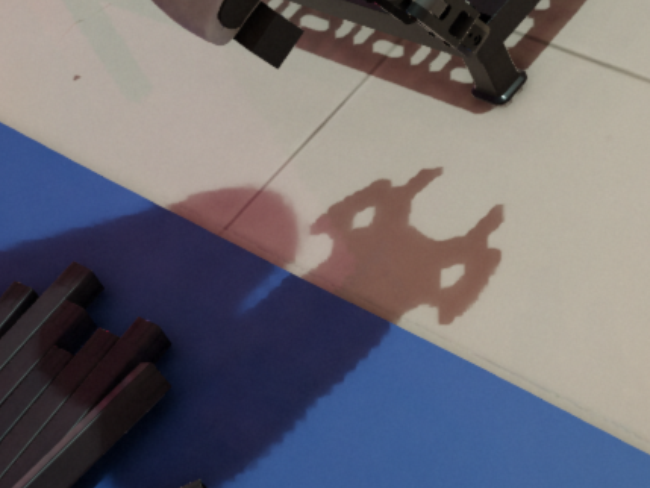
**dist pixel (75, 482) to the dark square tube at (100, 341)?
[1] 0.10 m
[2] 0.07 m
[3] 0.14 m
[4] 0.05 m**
1

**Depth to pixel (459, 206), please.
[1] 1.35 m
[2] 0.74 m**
1

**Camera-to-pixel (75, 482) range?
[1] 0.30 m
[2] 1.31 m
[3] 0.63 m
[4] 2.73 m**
2

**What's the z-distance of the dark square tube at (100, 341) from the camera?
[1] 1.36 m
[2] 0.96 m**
1

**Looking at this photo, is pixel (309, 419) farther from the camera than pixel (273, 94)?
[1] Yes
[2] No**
2

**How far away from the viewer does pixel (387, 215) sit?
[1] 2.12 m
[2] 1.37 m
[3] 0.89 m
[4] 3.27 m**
2

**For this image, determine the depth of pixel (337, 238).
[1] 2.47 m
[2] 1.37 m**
2

